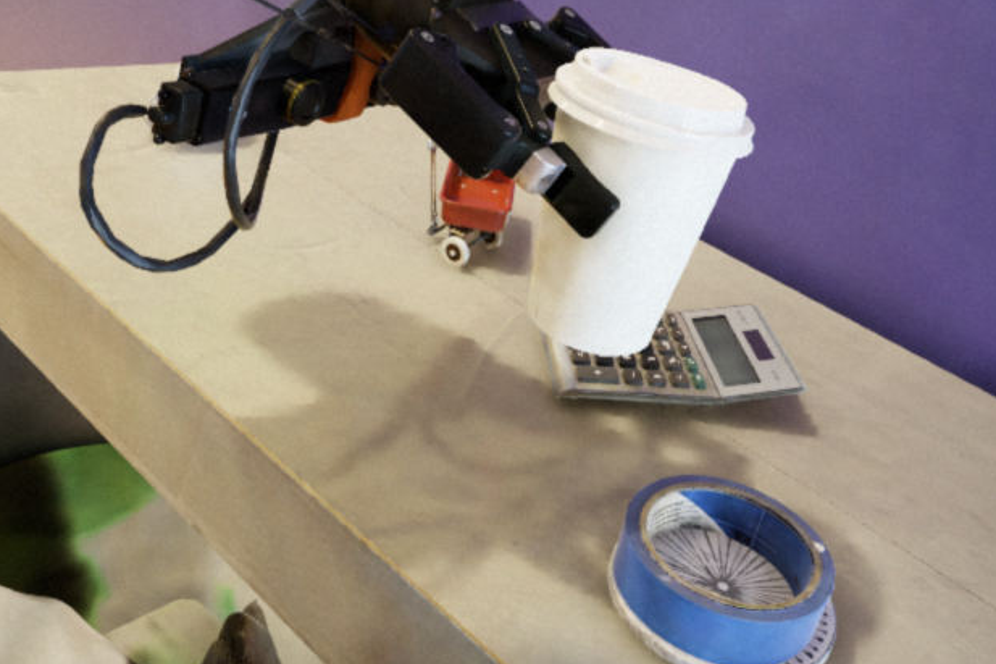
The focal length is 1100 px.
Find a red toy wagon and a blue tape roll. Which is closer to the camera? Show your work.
Red toy wagon: pixel (480, 196), depth ≈ 79.9 cm
Blue tape roll: pixel (804, 563), depth ≈ 49.4 cm
Comparison: 49.4 < 79.9
Closer to the camera: blue tape roll
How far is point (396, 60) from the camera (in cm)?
43.6
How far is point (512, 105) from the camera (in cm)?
46.0
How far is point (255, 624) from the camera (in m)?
0.969
